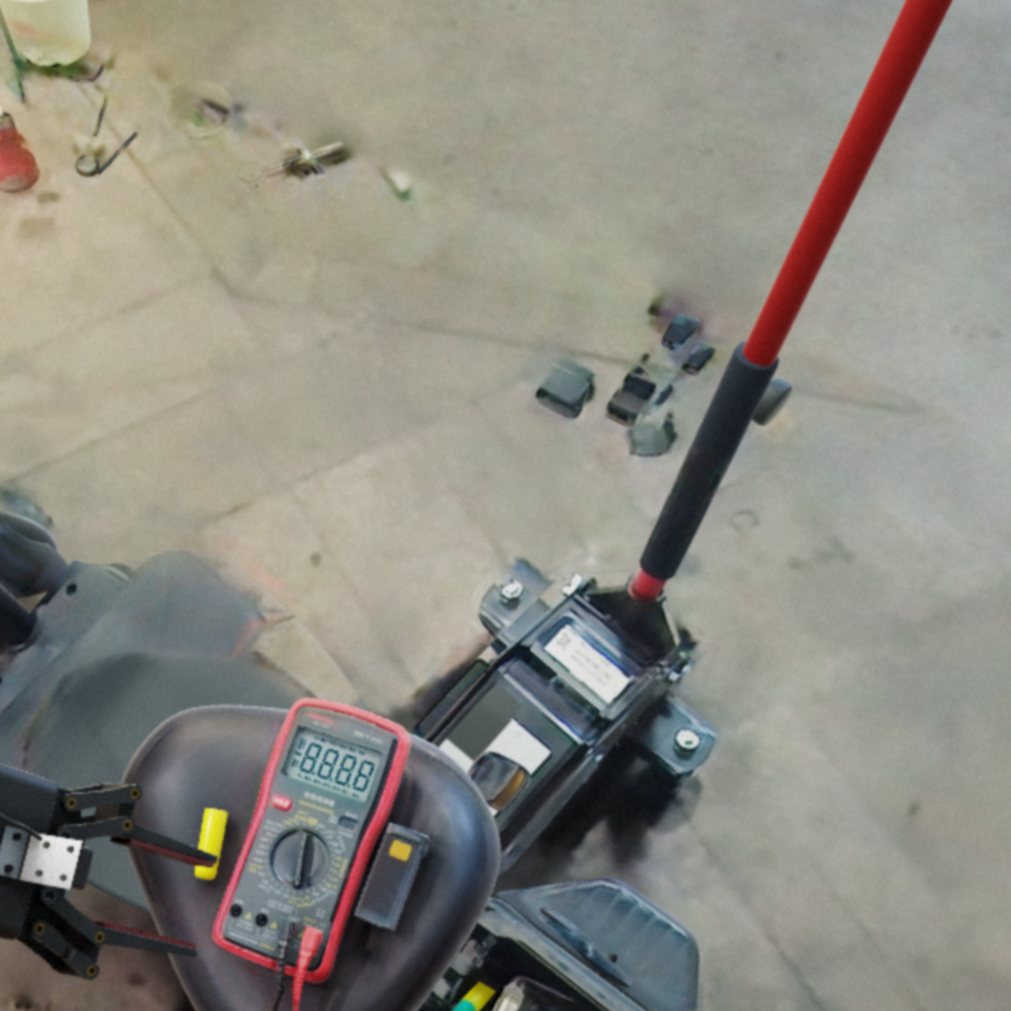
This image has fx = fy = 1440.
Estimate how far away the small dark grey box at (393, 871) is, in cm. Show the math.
Physical size ≈ 6.8 cm
Edges: (373, 924), (410, 830)
Size in the image = √((410 − 373)² + (924 − 830)²) = 101 px
Distance = focal length × physical size ÷ size in the image = 1440 × 6.8 ÷ 101 = 97.0 cm
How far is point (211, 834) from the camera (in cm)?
102.6
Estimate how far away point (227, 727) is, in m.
1.072
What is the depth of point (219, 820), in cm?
102.9
